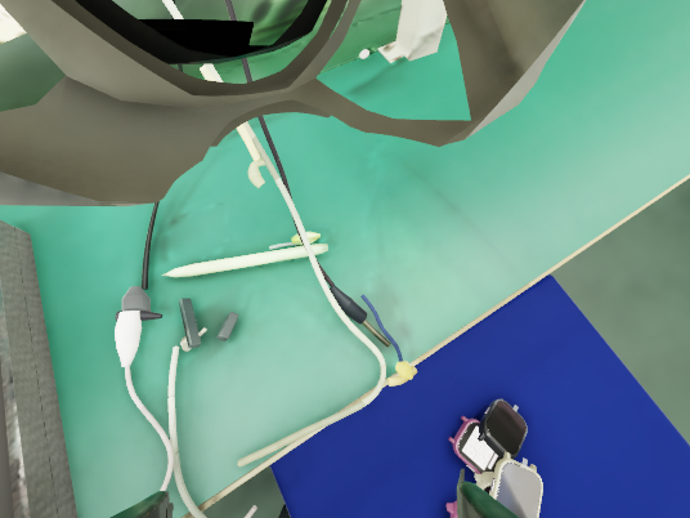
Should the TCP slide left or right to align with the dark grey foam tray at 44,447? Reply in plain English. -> To line up with the dark grey foam tray at 44,447, the gripper must shift left.
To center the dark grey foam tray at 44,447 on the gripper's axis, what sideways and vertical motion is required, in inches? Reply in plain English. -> In the tool frame, pointing the fingers straight at the dark grey foam tray at 44,447 calls for a shift of 8.3 in left and 3.5 in down.
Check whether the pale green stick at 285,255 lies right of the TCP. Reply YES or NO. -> NO
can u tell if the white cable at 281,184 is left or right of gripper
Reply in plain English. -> The white cable at 281,184 is positioned to the gripper's left.
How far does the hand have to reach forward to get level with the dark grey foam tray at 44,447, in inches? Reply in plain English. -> The axial distance from the jaws to the dark grey foam tray at 44,447 is 6.1 in.
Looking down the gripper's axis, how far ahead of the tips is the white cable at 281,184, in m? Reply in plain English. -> Depth-wise, along the approach, the white cable at 281,184 lies in front of the fingers by 0.183 m.
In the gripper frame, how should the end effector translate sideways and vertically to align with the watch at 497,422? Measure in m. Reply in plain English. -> Aligning the claw with the watch at 497,422 in the tool frame takes 0.152 m right and 0.129 m down.
